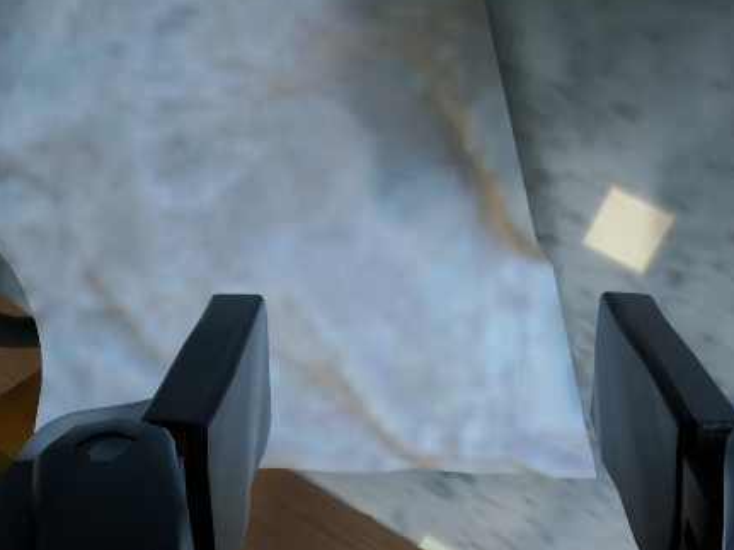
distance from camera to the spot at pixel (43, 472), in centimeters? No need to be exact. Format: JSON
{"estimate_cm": 8}

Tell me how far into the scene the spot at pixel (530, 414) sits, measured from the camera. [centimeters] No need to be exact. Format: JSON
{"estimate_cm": 16}

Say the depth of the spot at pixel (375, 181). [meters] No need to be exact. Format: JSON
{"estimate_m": 0.16}

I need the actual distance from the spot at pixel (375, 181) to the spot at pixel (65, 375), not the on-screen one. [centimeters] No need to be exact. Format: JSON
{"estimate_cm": 9}

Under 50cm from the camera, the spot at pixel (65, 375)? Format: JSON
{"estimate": true}

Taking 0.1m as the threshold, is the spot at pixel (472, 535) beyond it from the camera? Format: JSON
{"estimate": true}

